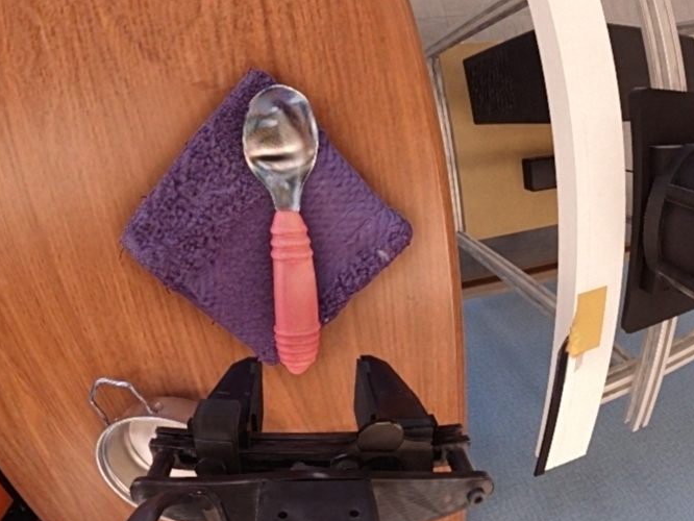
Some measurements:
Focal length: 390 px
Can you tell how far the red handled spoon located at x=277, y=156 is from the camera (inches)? 6.2 in
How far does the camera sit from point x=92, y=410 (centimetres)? 20.4 cm
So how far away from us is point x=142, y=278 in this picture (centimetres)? 18.2 cm
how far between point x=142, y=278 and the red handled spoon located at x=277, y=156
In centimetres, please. 9.6 cm
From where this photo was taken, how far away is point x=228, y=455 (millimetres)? 99 mm
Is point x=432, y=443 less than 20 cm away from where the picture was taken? yes
